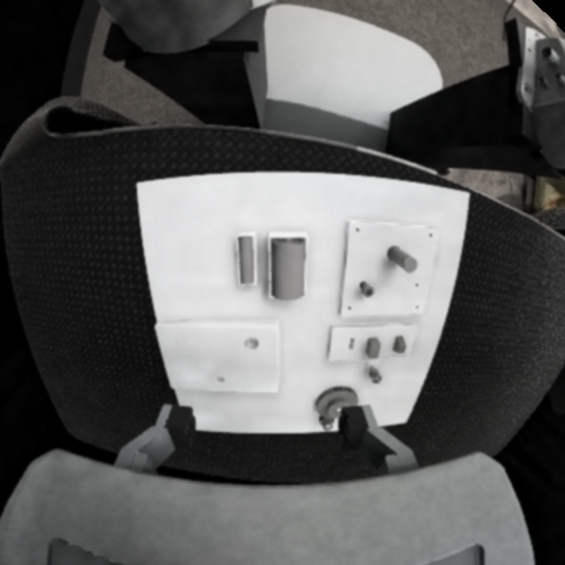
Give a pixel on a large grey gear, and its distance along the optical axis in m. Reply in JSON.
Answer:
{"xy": [334, 398], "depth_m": 0.357}

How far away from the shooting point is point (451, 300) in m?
0.326

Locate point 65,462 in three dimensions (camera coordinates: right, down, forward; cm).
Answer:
(-8.6, 7.1, 6.6)

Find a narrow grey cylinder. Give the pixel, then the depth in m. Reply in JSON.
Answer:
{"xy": [247, 253], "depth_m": 0.272}

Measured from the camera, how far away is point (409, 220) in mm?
278

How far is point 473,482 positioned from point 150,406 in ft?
1.479

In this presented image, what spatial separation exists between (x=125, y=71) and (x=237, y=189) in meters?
1.141

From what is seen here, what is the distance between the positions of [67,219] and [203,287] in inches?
8.16

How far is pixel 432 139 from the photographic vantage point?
0.457 m

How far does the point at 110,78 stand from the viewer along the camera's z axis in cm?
77.8

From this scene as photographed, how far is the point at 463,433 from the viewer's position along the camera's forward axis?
453mm

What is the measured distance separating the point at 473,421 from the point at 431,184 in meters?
0.511

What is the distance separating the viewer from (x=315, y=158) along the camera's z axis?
0.259m

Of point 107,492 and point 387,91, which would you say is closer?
point 107,492

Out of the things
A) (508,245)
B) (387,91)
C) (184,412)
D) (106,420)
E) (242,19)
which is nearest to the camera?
(184,412)

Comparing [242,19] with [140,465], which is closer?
[140,465]

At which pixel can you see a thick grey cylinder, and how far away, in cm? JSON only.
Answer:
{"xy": [289, 288], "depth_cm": 26.9}

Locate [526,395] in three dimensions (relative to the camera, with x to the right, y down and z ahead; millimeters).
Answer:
(599, 262, 432)

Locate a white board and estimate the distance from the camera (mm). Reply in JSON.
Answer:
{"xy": [197, 223], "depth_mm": 273}

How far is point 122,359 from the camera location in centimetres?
34.4

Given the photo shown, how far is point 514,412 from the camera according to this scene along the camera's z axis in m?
0.451
